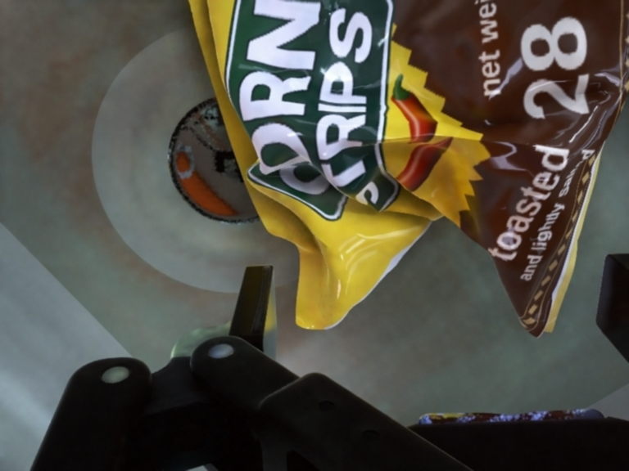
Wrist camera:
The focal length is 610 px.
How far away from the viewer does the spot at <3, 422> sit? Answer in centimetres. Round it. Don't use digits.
twenty centimetres
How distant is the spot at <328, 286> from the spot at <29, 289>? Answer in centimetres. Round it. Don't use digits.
eleven centimetres
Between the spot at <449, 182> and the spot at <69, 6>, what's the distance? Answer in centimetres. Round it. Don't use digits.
twelve centimetres
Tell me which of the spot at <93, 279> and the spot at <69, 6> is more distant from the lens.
the spot at <93, 279>
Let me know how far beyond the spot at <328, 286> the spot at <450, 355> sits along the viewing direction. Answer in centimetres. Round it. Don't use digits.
six centimetres
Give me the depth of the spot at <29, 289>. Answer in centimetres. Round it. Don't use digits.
twenty-one centimetres
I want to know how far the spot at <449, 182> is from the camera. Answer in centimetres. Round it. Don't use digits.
sixteen centimetres
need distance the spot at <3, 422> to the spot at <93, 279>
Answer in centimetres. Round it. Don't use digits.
five centimetres
